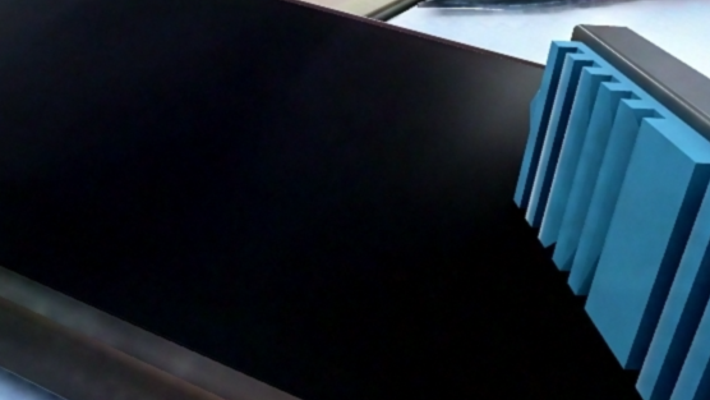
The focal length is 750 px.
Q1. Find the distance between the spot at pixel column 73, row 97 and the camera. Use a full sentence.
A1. From the viewpoint of this photo, the spot at pixel column 73, row 97 is 97mm away.

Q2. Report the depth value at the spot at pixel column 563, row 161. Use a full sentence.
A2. The distance from the camera to the spot at pixel column 563, row 161 is 81mm.

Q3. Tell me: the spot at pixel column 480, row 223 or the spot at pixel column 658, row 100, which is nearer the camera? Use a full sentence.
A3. For the spot at pixel column 480, row 223 versus the spot at pixel column 658, row 100, closer to the camera is the spot at pixel column 658, row 100.

